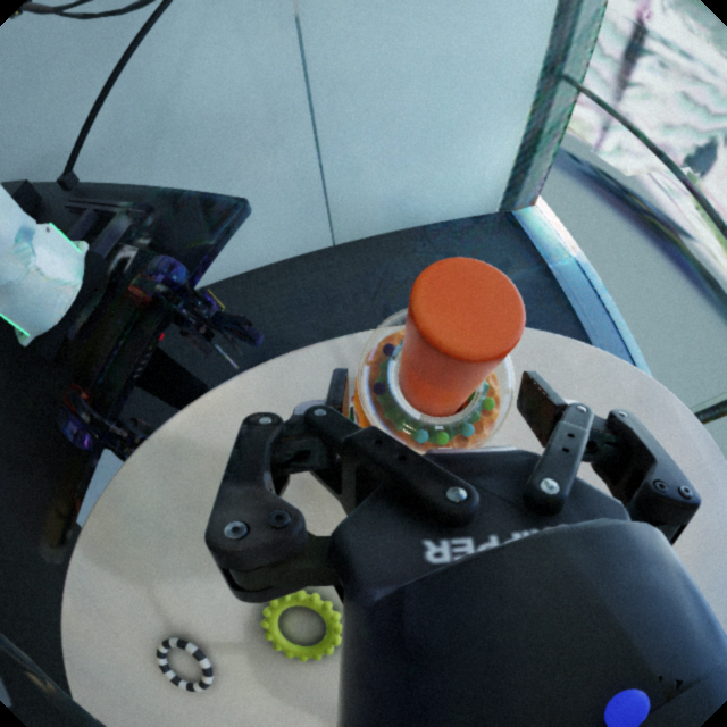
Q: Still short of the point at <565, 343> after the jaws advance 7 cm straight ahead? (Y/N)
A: Y
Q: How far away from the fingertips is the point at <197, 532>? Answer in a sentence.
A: The separation between the fingertips and the point at <197, 532> measures 24.6 cm.
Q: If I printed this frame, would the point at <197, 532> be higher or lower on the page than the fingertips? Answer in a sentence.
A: In the frame, the point at <197, 532> appears lower than the fingertips.
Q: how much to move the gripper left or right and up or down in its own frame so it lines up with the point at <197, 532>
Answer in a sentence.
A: To line the gripper up with the point at <197, 532> in its own frame, it should move 18.4 cm to the left and 16.3 cm down.
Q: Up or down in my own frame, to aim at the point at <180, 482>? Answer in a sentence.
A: Per the wrist feed, pointing the jaws at the point at <180, 482> needs a move down.
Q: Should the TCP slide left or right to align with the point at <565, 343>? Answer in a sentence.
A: Aligning the TCP with the point at <565, 343> requires a shift to the right.
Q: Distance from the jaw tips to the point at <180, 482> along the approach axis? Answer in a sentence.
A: The along-axis distance from the fingertips to the point at <180, 482> works out to 4.3 cm.
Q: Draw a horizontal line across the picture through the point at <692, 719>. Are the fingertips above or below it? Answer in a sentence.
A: In the picture, the fingertips are above the point at <692, 719>.
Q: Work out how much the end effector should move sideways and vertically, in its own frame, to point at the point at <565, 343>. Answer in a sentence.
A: The in-plane displacement from the gripper axis to the point at <565, 343> amounts to 16.7 cm to the right and 2.9 cm down.
